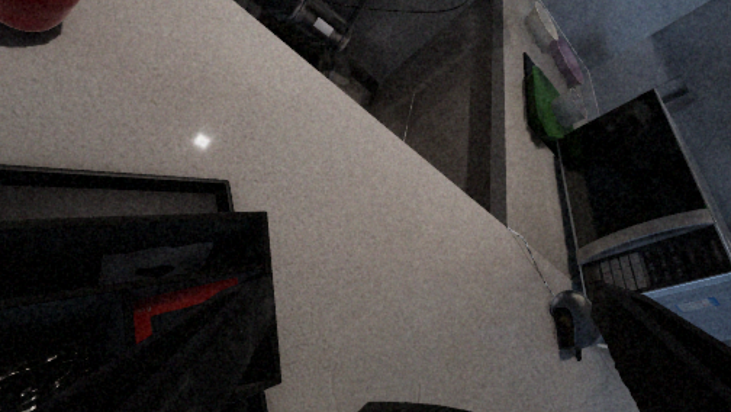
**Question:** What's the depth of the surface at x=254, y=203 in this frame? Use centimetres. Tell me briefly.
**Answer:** The surface at x=254, y=203 sits 39.3 centimetres from the camera.

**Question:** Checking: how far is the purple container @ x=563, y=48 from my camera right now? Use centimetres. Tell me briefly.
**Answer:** In camera coordinates, the purple container @ x=563, y=48 has a depth of 151.5 centimetres.

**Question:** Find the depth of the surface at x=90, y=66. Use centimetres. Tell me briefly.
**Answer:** The z-distance from the camera to the surface at x=90, y=66 is 35.2 centimetres.

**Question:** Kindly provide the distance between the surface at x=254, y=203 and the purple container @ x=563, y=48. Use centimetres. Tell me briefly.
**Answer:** The surface at x=254, y=203 and the purple container @ x=563, y=48 sit about 159.6 centimetres from each other.

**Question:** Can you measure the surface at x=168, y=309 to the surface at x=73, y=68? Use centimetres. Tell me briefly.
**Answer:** The distance from the surface at x=168, y=309 to the surface at x=73, y=68 is 21.2 centimetres.

